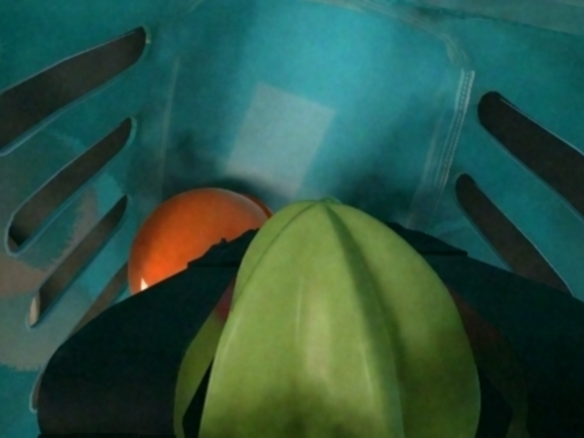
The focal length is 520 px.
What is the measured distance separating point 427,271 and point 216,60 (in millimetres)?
131

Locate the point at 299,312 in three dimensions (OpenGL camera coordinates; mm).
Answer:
(1, -13, -71)

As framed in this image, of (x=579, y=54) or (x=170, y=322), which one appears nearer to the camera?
(x=170, y=322)

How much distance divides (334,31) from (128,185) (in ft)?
0.307

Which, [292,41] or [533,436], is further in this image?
[292,41]

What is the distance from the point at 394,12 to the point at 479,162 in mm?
59

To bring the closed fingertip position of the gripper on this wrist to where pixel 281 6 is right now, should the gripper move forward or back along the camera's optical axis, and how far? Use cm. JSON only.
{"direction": "forward", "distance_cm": 2.5}

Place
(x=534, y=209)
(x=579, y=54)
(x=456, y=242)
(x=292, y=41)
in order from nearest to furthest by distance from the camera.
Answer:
1. (x=579, y=54)
2. (x=534, y=209)
3. (x=292, y=41)
4. (x=456, y=242)

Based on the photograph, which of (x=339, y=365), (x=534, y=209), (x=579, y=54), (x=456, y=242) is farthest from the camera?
(x=456, y=242)

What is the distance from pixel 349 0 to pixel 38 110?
12.1 centimetres

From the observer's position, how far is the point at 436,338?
0.079 m

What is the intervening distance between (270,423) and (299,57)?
0.137 m

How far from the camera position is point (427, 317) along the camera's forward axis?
0.077 meters

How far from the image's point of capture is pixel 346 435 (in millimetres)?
68

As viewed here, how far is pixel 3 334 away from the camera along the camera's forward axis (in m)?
0.137

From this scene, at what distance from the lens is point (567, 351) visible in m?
0.070

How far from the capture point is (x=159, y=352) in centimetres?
7.6

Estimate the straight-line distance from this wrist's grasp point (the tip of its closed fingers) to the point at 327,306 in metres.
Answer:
0.080

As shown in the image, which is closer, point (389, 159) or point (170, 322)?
point (170, 322)

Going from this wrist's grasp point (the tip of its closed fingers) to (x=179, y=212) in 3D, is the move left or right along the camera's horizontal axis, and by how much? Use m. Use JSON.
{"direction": "left", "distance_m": 0.046}

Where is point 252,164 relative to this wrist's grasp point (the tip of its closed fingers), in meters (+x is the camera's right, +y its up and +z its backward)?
(-0.023, 0.026, -0.059)

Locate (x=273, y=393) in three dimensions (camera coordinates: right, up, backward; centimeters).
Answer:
(-0.3, -2.4, -7.3)

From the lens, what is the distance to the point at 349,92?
0.189m

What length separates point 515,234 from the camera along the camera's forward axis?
23.0 cm

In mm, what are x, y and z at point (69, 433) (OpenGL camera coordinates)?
(-31, -30, -73)

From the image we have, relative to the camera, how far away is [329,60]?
18.3cm
